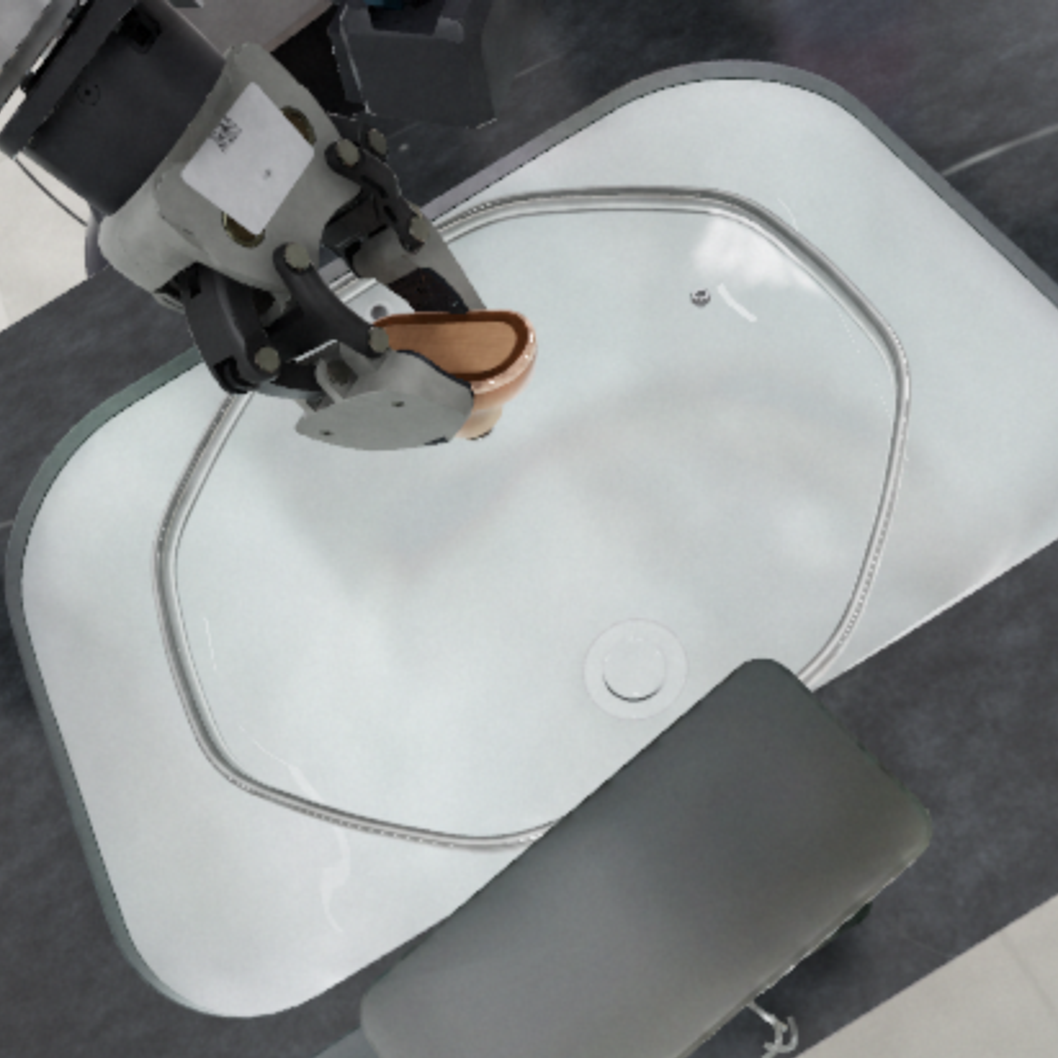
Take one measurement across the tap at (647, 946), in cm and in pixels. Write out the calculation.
True size ~ 4.3 cm
Opposite edges: (548, 830), (719, 1029)
Apparent size = sqrt((719 - 548)**2 + (1029 - 830)**2) = 262 px
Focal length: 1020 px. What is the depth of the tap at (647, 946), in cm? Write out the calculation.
Distance from the camera = focal length * true size / apparent size = 1020 * 4.3 / 262 = 16.7 cm
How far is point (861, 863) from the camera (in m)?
0.17
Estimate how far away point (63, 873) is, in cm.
40.1
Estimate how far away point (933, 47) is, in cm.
45.8
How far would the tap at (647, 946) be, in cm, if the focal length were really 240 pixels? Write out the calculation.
Distance from the camera = focal length * true size / apparent size = 240 * 4.3 / 262 = 3.9 cm
